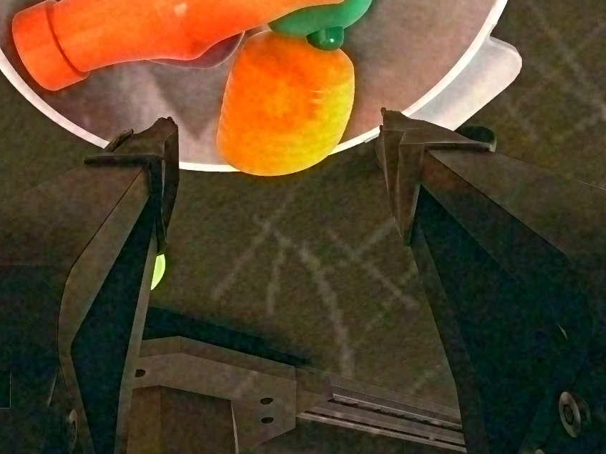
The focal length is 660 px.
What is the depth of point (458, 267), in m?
0.119
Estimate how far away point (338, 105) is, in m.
0.167
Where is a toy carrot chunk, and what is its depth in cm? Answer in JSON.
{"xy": [291, 127], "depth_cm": 16.6}
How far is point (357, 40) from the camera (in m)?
0.197
